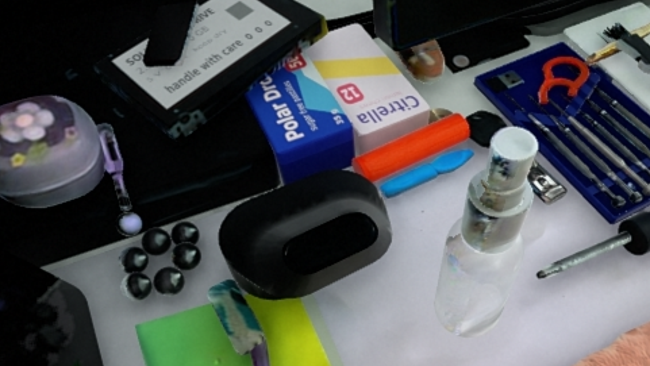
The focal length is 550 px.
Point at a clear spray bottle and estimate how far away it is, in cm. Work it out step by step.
Pixel: (470, 281)
Endpoints: (439, 271), (510, 289)
Span in pixels = sqrt((510 - 439)^2 + (289 - 271)^2) = 73 px
Real span ≈ 2.9 cm
Distance = focal length * real span / span in pixels = 550 * 2.9 / 73 = 21.8 cm
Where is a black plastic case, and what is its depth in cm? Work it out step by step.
Pixel: (266, 237)
Endpoints: (228, 267), (384, 204)
Span in pixels = sqrt((384 - 228)^2 + (267 - 204)^2) = 168 px
Real span ≈ 7.5 cm
Distance = focal length * real span / span in pixels = 550 * 7.5 / 168 = 24.6 cm
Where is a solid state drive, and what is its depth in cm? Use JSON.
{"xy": [246, 20], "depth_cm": 29.8}
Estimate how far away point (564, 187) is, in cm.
28.4
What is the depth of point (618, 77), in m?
0.329
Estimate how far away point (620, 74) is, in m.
0.330
